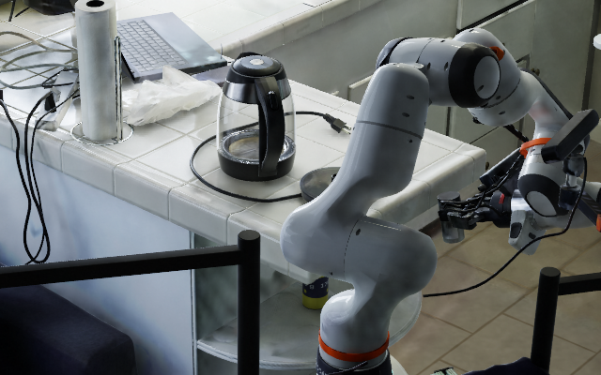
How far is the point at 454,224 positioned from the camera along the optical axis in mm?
2918

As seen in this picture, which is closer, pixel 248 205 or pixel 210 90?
pixel 248 205

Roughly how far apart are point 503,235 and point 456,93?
2338 mm

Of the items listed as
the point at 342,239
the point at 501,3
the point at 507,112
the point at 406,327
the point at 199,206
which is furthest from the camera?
the point at 501,3

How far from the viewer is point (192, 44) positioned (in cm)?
355.6

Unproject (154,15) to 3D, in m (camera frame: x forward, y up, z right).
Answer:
(3.708, 0.421, -0.357)

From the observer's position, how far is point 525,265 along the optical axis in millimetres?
4532

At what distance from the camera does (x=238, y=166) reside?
298.0cm

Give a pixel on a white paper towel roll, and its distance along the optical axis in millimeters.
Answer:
(95, 89), 3087 millimeters

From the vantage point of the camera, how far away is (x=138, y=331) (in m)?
3.190

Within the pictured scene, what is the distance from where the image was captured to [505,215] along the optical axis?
285.7cm

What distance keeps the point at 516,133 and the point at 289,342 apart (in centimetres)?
65.9

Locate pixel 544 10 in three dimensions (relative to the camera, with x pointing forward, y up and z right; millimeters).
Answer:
(4775, 557, 766)

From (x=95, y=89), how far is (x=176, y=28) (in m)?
0.593

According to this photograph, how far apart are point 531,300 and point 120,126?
1670 mm

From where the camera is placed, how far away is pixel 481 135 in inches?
185.22

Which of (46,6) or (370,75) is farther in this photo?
(370,75)

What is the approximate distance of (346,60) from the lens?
13.201ft

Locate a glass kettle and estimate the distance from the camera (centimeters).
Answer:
[262, 143], 294.4 centimeters
